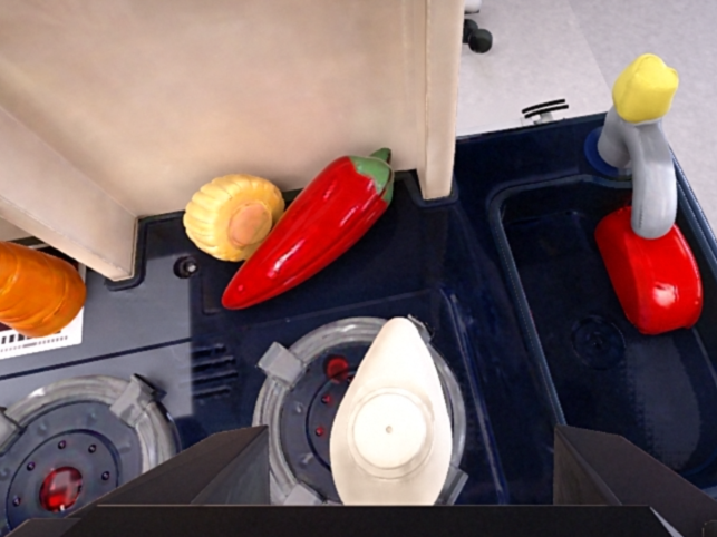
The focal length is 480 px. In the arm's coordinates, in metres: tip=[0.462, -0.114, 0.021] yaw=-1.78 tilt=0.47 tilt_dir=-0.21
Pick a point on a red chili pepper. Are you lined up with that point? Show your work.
Red chili pepper: pixel (330, 226)
Going straight down, the gripper lands at: (414, 488)
Offset right in the picture ≈ -0.036 m
Offset up in the picture ≈ 0.092 m
Picture right, in the arm's axes = (cos(yaw), sin(yaw)) = (cos(-1.78), sin(-1.78)) = (-0.208, -0.978)
Picture up, in the arm's axes = (-sin(yaw), cos(yaw)) = (0.978, -0.208)
Move = offset right × picture right + offset up × picture up = -0.036 × (-0.208, -0.978) + 0.092 × (0.978, -0.208) = (0.097, 0.016) m
Goal = tip + move = (0.462, -0.114) + (0.097, 0.016) = (0.559, -0.098) m
Length of the move = √(0.097² + 0.016²) = 0.098 m
Lined up (within 0.02 m)? 0.098 ≥ 0.02, so no
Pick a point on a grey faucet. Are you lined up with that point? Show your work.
Grey faucet: pixel (643, 134)
Going straight down, the gripper lands at: (414, 488)
Offset right in the picture ≈ 0.090 m
Offset up in the picture ≈ 0.125 m
Picture right, in the arm's axes = (cos(yaw), sin(yaw)) = (cos(-1.78), sin(-1.78)) = (-0.208, -0.978)
Picture up, in the arm's axes = (-sin(yaw), cos(yaw)) = (0.978, -0.208)
Move = offset right × picture right + offset up × picture up = 0.090 × (-0.208, -0.978) + 0.125 × (0.978, -0.208) = (0.104, -0.114) m
Goal = tip + move = (0.462, -0.114) + (0.104, -0.114) = (0.566, -0.228) m
Length of the move = √(0.104² + (-0.114)²) = 0.154 m
Lined up (within 0.02 m)? 0.154 ≥ 0.02, so no
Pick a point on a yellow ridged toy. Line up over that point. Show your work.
Yellow ridged toy: pixel (217, 231)
Going straight down, the gripper lands at: (414, 488)
Offset right in the picture ≈ -0.079 m
Offset up in the picture ≈ 0.088 m
Picture right, in the arm's axes = (cos(yaw), sin(yaw)) = (cos(-1.78), sin(-1.78)) = (-0.208, -0.978)
Picture up, in the arm's axes = (-sin(yaw), cos(yaw)) = (0.978, -0.208)
Move = offset right × picture right + offset up × picture up = -0.079 × (-0.208, -0.978) + 0.088 × (0.978, -0.208) = (0.102, 0.059) m
Goal = tip + move = (0.462, -0.114) + (0.102, 0.059) = (0.564, -0.055) m
Length of the move = √(0.102² + 0.059²) = 0.118 m
Lined up before moving (within 0.02 m)? 0.118 ≥ 0.02, so no
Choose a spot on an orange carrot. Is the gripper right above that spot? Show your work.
Orange carrot: pixel (58, 296)
Going straight down, the gripper lands at: (414, 488)
Offset right in the picture ≈ -0.147 m
Offset up in the picture ≈ 0.067 m
Picture right, in the arm's axes = (cos(yaw), sin(yaw)) = (cos(-1.78), sin(-1.78)) = (-0.208, -0.978)
Picture up, in the arm's axes = (-sin(yaw), cos(yaw)) = (0.978, -0.208)
Move = offset right × picture right + offset up × picture up = -0.147 × (-0.208, -0.978) + 0.067 × (0.978, -0.208) = (0.096, 0.130) m
Goal = tip + move = (0.462, -0.114) + (0.096, 0.130) = (0.558, 0.016) m
Length of the move = √(0.096² + 0.130²) = 0.162 m
Lined up (within 0.02 m)? 0.162 ≥ 0.02, so no
